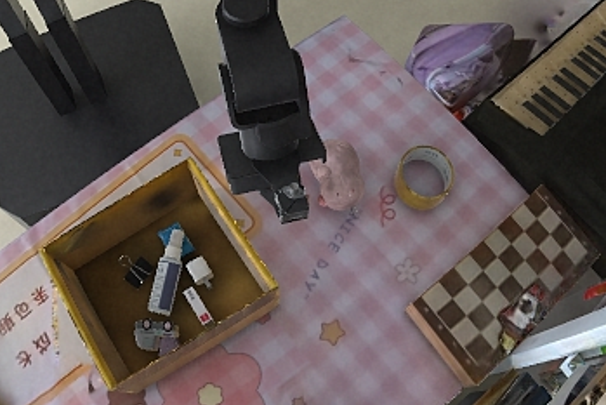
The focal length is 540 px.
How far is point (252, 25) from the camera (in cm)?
47.3
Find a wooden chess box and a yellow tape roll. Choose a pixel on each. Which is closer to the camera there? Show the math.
Wooden chess box: at (457, 308), depth ≈ 66.4 cm
Yellow tape roll: at (419, 200), depth ≈ 73.9 cm
Compare the depths: 66.4 < 73.9
Closer: wooden chess box
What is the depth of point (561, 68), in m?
0.813
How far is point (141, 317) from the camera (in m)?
0.743
